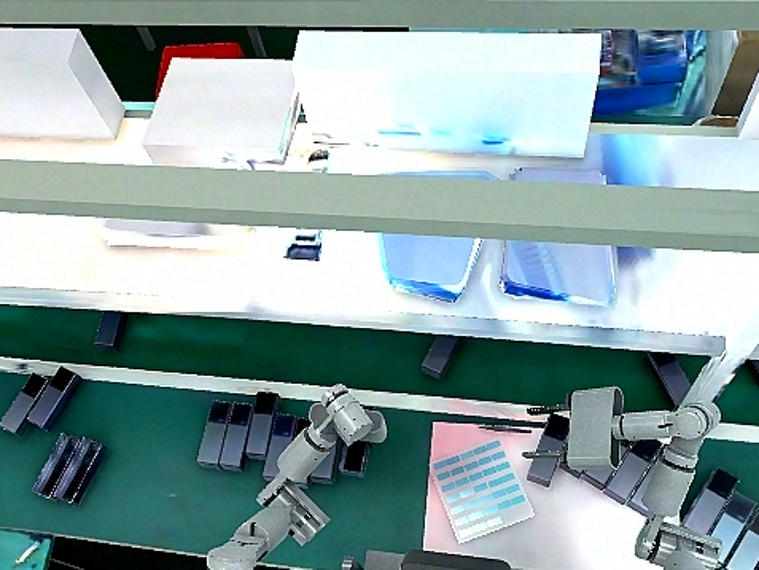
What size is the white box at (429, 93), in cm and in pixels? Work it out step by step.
Physical span ≈ 55.8 cm
Edge pixels: (299, 92), (594, 95)
Apparent span = sqrt((594 - 299)^2 + (95 - 92)^2) = 295 px
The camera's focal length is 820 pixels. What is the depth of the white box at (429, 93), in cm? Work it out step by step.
Distance = focal length * physical span / apparent span = 820 * 55.8 / 295 = 155.1 cm
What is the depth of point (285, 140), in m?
1.72
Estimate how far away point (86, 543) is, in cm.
281.0
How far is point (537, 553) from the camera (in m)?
1.86
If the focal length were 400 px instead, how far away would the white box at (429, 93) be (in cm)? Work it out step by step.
Distance = focal length * physical span / apparent span = 400 * 55.8 / 295 = 75.7 cm
